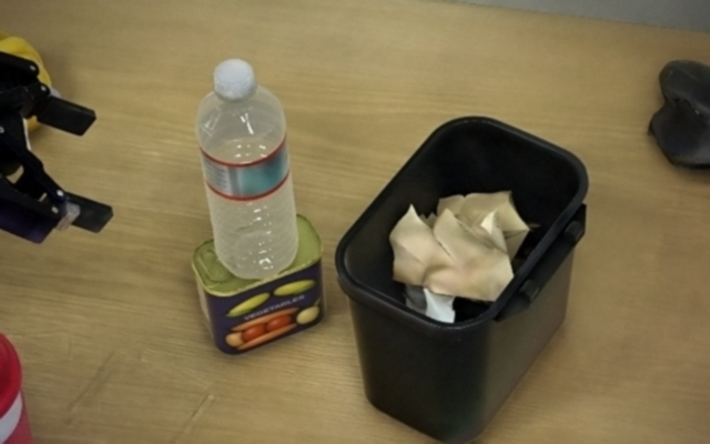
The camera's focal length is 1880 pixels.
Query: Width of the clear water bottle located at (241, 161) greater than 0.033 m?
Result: yes
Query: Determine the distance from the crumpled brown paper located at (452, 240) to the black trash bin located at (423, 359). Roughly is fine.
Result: approximately 0.1 m
